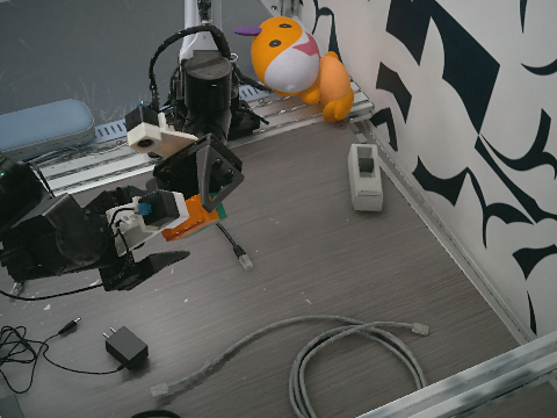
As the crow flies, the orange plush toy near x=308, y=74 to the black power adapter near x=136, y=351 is 0.6 m.
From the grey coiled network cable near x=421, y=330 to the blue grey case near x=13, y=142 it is 0.7 m.
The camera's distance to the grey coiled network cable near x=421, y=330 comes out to 1.4 m.
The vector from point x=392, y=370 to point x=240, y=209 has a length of 0.4 m.
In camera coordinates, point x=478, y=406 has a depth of 0.9 m.
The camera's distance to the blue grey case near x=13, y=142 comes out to 1.5 m.
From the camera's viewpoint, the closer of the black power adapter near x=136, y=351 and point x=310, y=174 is the black power adapter near x=136, y=351.
